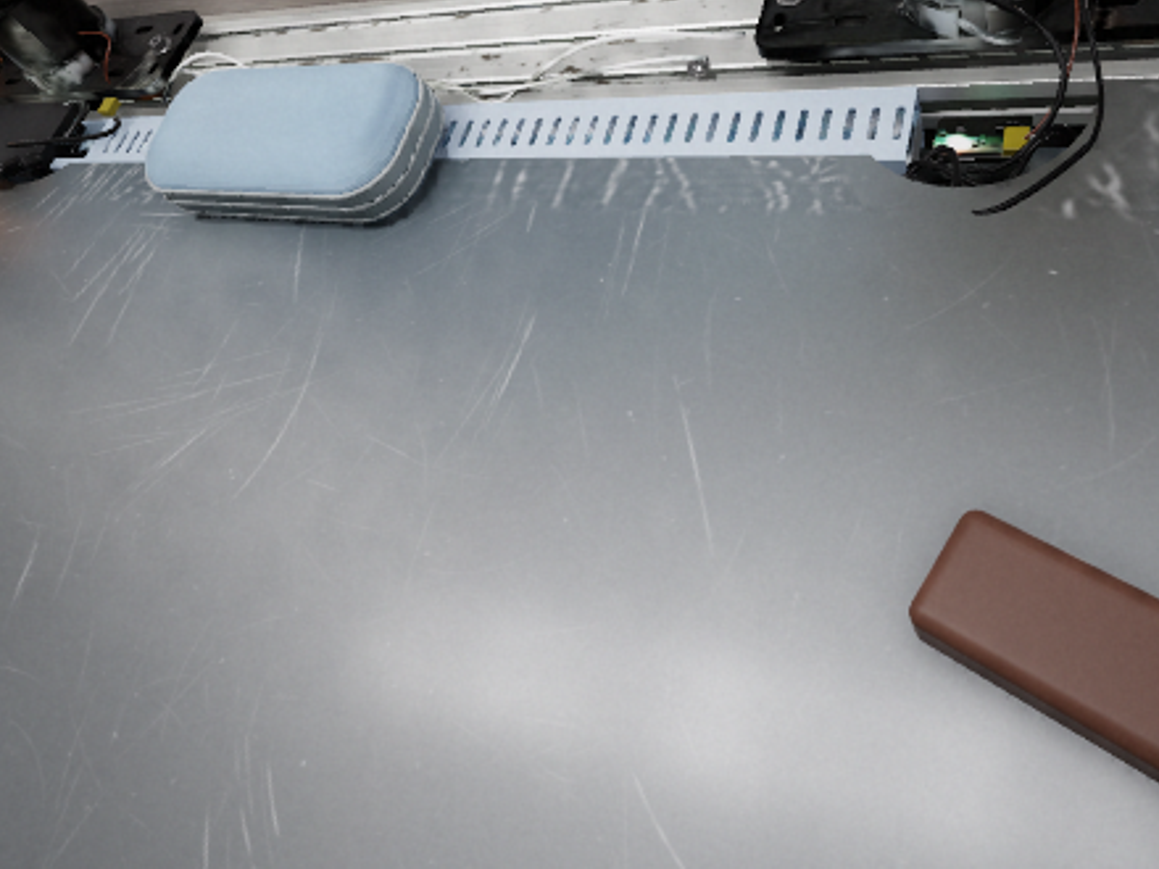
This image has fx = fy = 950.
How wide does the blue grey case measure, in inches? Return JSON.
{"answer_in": 3.5}

